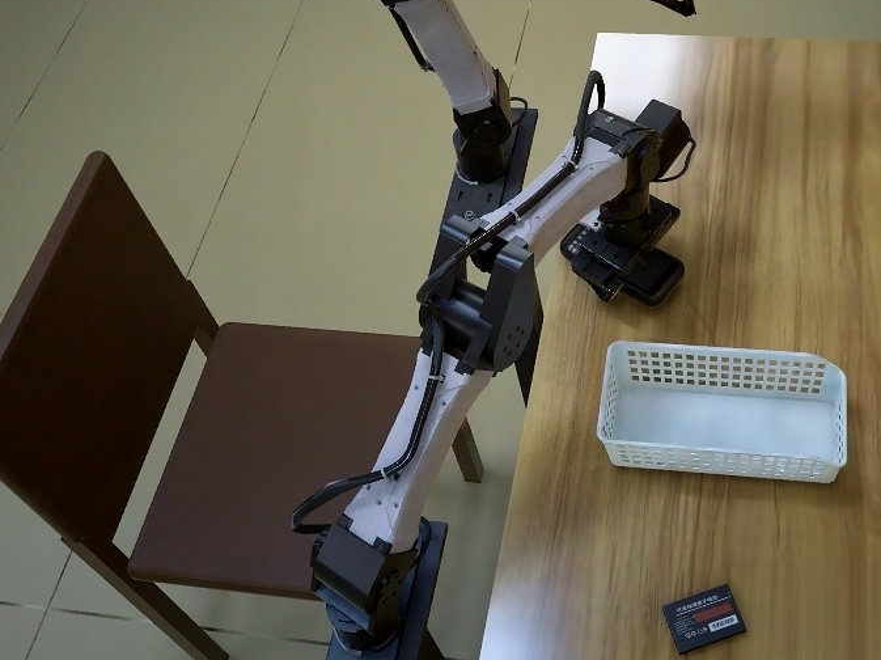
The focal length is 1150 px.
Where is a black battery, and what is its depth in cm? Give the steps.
Position in the image: (708, 618)
Edges: (670, 631), (736, 607)
Span in pixels = √((736 - 670)² + (631 - 607)²) = 70 px
True span ≈ 7.1 cm
Depth = focal length · true span / span in pixels = 1150 · 7.1 / 70 = 116.6 cm
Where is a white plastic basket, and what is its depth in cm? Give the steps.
Position in the image: (810, 423)
Edges: (719, 473), (729, 348)
Span in pixels = √((729 - 719)² + (473 - 348)²) = 125 px
True span ≈ 13.8 cm
Depth = focal length · true span / span in pixels = 1150 · 13.8 / 125 = 127.0 cm
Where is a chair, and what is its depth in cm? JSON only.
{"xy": [38, 380], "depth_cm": 138.3}
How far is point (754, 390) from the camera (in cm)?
129.7
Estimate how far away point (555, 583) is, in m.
1.199
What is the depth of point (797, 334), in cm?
135.2
